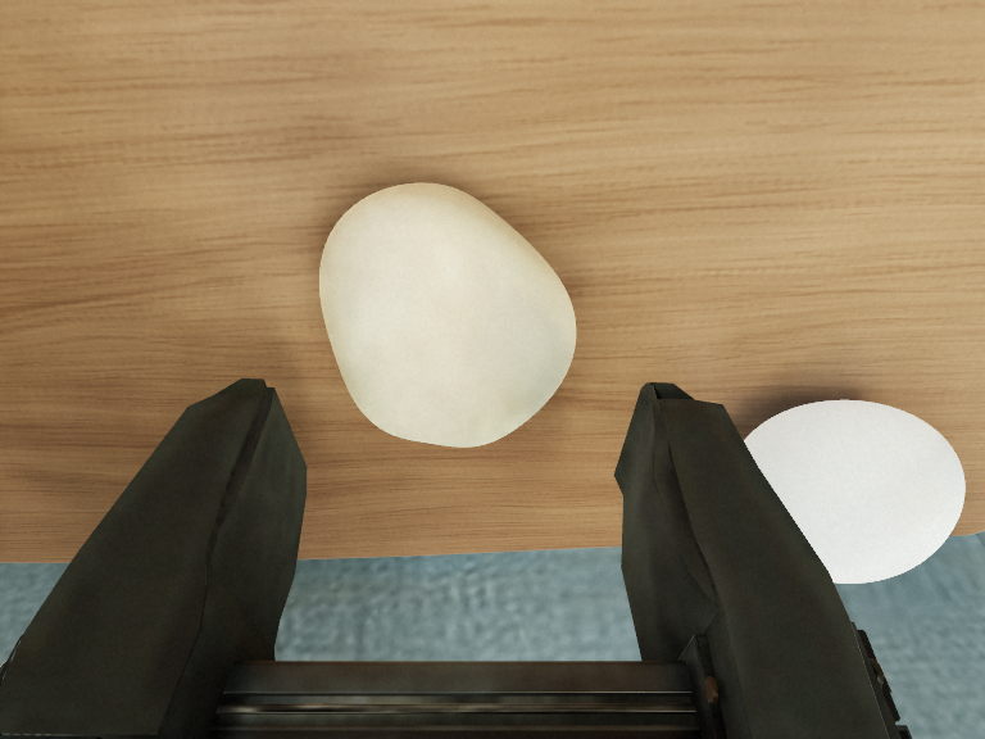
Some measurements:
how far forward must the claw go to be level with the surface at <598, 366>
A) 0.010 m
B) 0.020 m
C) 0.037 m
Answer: C) 0.037 m
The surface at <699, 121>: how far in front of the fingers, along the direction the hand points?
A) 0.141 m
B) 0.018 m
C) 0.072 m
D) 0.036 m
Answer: D) 0.036 m
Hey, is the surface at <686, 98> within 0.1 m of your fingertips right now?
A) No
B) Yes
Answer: B) Yes
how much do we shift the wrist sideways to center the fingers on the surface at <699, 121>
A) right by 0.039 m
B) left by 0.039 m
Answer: A) right by 0.039 m
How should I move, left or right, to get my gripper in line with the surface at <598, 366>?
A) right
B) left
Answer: A) right
